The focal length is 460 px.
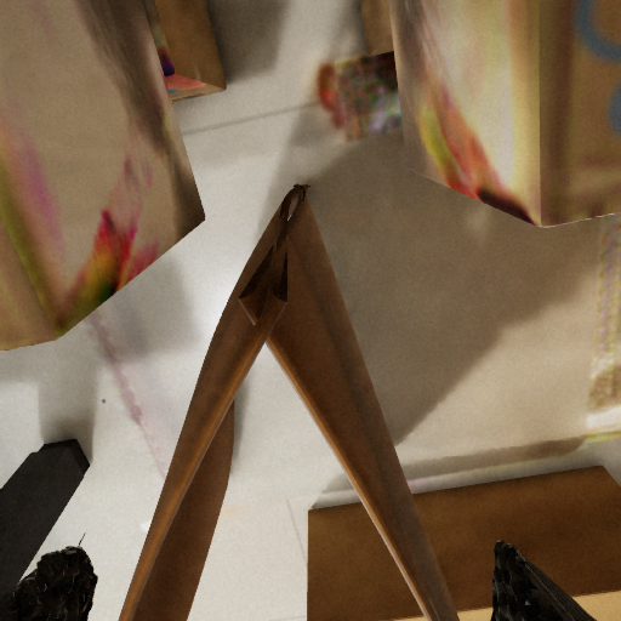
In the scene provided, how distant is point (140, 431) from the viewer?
1.588ft

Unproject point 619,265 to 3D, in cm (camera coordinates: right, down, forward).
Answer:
(27.7, -4.1, 41.0)

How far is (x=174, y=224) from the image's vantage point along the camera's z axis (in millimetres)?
193

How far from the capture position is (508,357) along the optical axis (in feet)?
1.467

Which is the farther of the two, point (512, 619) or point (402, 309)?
point (402, 309)

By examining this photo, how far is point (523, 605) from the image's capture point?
8.4cm

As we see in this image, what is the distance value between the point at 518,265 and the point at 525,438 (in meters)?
0.198

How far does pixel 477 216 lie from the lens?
1.288 ft

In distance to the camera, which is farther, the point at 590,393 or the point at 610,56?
the point at 590,393

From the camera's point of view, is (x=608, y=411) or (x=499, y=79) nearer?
(x=499, y=79)

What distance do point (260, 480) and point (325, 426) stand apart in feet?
1.386

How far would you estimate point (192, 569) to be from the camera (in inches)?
13.57

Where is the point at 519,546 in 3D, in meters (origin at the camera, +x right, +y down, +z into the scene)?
(0.199, 0.224, 0.433)

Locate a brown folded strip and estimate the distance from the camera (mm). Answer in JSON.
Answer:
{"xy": [315, 341], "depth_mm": 144}

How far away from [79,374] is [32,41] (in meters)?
0.399

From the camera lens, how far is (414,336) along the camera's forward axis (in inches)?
17.27

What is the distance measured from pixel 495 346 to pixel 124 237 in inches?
15.17

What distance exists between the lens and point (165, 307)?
0.427 metres
